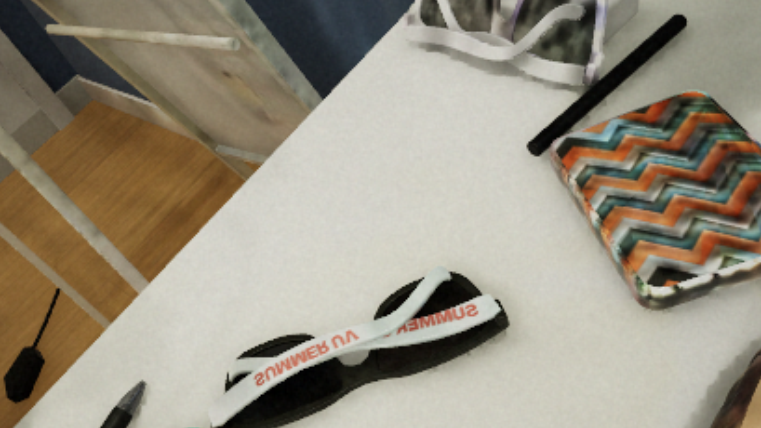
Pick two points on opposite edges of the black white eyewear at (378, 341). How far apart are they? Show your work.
True size ≈ 13.9 cm
Edges: (209, 416), (488, 294)
Size in pixels = √((488 − 209)² + (416 − 294)²) = 305 px
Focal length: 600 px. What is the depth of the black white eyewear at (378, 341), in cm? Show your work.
Depth = focal length × true size / size in pixels = 600 × 13.9 / 305 = 27.3 cm
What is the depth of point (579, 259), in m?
0.287
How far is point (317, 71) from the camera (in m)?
1.114
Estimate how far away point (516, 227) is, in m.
0.311
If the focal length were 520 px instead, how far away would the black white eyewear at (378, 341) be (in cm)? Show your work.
Depth = focal length × true size / size in pixels = 520 × 13.9 / 305 = 23.7 cm
